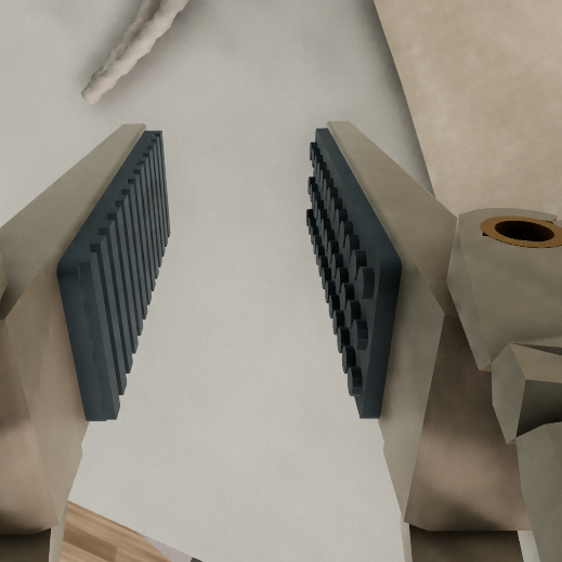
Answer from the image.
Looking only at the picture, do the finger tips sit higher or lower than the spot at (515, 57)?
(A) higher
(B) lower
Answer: (B)
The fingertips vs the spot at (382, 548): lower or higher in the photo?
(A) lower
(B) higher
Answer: (B)
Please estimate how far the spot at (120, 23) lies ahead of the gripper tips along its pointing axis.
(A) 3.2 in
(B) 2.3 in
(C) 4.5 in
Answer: (B)
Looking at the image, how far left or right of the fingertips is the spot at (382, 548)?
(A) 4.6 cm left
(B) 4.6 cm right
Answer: (B)
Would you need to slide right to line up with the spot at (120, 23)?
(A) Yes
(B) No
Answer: (B)
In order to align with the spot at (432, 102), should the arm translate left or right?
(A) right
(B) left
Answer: (A)
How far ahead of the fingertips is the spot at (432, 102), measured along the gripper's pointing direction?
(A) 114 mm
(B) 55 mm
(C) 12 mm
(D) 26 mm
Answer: (D)
